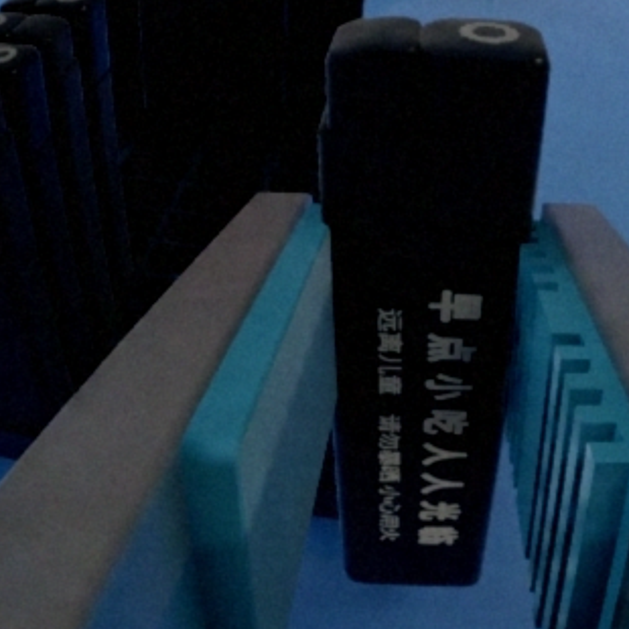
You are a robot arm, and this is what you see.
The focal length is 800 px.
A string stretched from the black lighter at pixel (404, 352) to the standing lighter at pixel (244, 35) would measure 0.148m.
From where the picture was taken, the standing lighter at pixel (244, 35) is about 0.204m away.
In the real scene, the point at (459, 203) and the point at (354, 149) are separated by 0.011m, point to point.
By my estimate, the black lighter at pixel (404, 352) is 0.081m from the camera.
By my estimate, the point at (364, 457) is 0.092m from the camera.
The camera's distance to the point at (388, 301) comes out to 0.077m.
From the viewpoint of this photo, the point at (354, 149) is 0.067m away.
